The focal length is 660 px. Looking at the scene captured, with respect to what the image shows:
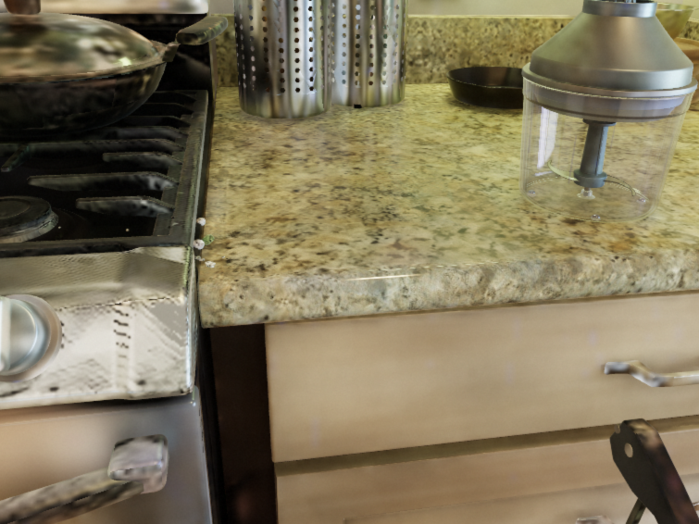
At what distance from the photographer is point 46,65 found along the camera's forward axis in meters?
0.585

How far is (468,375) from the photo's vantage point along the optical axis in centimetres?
52.2

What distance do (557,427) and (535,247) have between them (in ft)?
0.559

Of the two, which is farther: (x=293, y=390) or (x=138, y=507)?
(x=293, y=390)

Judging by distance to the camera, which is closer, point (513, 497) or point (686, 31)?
point (513, 497)

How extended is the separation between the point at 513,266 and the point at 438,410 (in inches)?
5.49

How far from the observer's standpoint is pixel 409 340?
0.498 meters

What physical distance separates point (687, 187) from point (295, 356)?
411 millimetres

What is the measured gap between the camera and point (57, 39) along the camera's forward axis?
1.997 ft

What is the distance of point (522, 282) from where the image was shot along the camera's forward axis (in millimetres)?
471

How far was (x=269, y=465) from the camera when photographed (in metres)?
0.551

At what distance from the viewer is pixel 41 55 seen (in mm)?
588

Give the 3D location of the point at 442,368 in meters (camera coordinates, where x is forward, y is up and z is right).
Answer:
(0.514, -0.083, 0.072)

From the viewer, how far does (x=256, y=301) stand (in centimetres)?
44.3

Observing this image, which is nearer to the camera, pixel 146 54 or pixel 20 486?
pixel 20 486

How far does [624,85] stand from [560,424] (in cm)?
28.2

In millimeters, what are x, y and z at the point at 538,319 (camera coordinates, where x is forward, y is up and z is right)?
(508, -45, 147)
